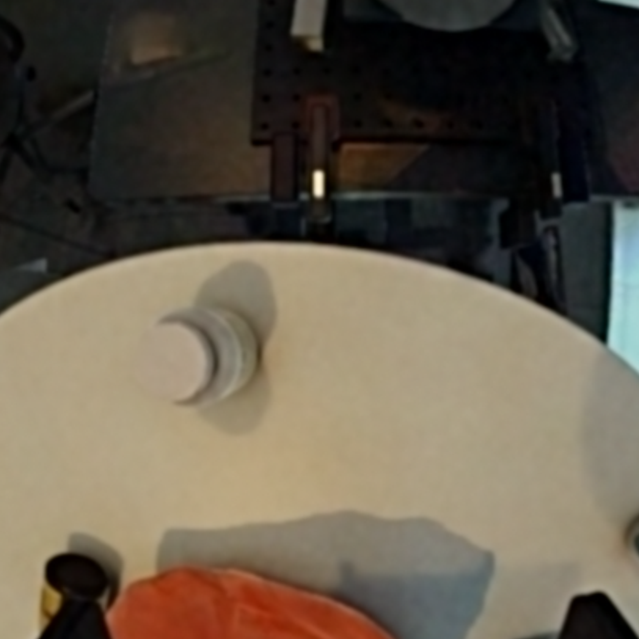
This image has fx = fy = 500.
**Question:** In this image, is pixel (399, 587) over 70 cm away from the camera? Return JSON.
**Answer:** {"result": false}

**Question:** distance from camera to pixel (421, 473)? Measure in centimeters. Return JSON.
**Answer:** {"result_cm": 32.9}

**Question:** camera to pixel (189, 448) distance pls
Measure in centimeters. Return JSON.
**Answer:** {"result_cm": 33.9}

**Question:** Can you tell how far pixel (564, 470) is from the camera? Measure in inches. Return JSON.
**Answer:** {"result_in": 12.7}

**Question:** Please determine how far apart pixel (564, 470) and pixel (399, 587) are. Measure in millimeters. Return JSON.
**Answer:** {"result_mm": 147}

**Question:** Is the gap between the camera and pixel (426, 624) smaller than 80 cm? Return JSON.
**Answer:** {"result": true}

